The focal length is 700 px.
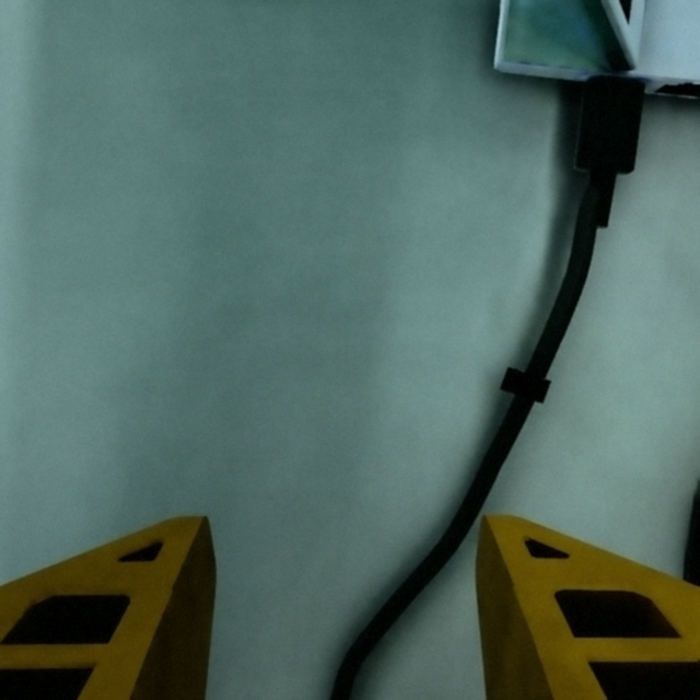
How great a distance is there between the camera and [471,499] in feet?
0.642

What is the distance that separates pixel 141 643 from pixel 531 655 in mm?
39

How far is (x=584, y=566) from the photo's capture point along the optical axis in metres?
0.084

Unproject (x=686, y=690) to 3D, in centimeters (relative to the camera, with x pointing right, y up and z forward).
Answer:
(3.3, -3.3, 6.9)

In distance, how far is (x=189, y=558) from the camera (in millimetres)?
88

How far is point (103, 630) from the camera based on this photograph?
82 mm

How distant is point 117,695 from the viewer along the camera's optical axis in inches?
2.44

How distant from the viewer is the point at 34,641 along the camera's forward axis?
0.252 feet

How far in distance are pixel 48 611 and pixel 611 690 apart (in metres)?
0.060

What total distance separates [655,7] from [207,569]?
16.7 centimetres

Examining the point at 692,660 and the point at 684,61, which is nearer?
the point at 692,660

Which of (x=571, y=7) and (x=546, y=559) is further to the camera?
(x=571, y=7)

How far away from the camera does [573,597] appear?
0.080m

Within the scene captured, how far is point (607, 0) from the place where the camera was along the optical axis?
134 mm

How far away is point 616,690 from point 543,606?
10 mm

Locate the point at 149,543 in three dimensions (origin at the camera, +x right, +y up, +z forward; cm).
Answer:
(-2.6, -2.5, 9.0)
